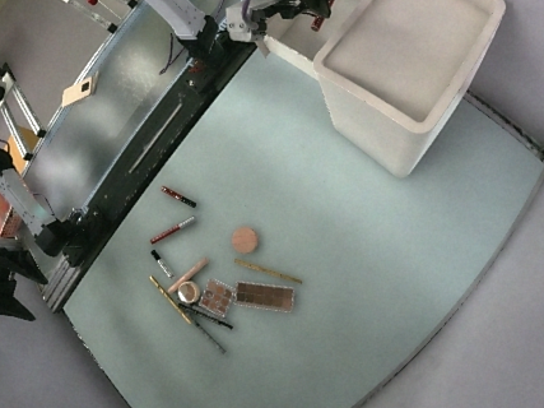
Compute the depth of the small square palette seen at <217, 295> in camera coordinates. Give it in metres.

0.705 meters

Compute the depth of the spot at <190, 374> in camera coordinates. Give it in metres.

0.713 meters

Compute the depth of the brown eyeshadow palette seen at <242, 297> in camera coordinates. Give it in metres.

0.688 meters

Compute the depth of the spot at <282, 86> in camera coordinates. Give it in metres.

0.730 meters

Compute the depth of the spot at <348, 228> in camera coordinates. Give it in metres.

0.656 meters

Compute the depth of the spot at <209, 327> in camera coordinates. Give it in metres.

0.714 meters

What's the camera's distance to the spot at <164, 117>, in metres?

0.814 meters

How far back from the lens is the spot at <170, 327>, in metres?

0.742 meters

